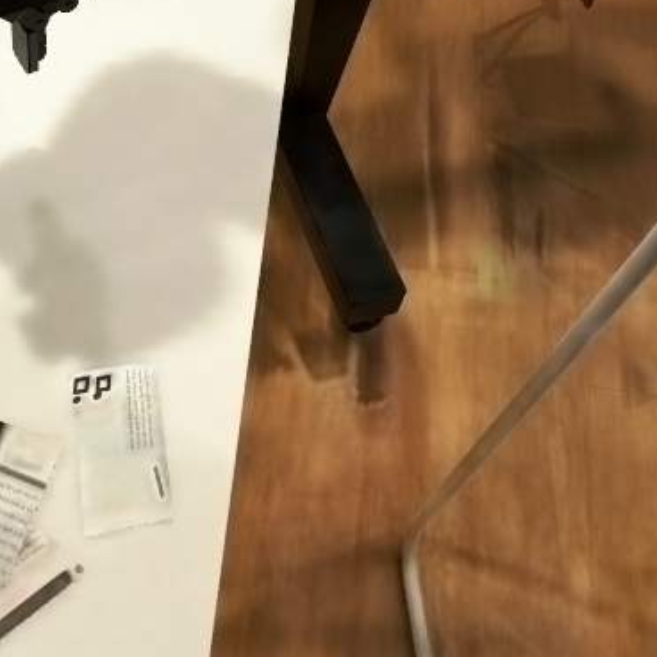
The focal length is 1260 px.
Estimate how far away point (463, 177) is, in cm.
178.1
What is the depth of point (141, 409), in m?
0.697
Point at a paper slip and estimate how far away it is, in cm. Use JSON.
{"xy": [104, 413], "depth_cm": 69.2}
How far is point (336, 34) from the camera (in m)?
1.494
